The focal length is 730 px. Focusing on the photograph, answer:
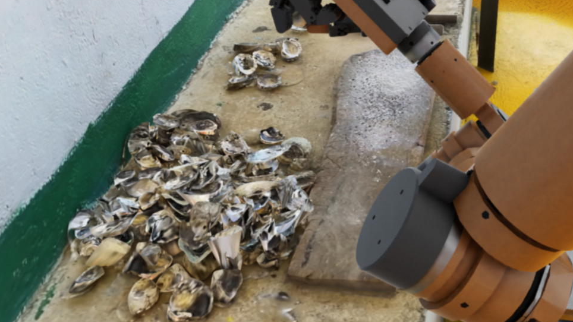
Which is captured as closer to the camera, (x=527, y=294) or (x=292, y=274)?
(x=527, y=294)

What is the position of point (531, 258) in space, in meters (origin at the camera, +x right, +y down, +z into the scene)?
(0.186, 0.074, 0.554)

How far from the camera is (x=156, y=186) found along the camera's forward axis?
1.10 m

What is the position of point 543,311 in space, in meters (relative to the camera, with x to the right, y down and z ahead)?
(0.209, 0.122, 0.594)

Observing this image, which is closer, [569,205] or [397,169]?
[569,205]

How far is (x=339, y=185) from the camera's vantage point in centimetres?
107.2

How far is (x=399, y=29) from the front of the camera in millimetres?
791

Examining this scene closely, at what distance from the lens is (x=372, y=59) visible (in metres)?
1.36

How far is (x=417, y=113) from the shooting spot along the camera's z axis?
3.888 ft

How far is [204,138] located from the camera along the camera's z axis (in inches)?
47.52

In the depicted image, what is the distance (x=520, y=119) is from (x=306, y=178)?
583 millimetres

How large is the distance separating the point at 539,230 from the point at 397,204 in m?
0.12

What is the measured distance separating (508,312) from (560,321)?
1.355 ft

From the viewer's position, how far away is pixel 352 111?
1.23 meters

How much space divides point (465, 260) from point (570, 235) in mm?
86

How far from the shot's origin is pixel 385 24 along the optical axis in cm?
79.4

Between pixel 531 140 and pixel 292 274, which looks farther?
pixel 292 274

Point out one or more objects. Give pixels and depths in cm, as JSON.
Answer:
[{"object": "oyster shell", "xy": [280, 218], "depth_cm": 100.5}]
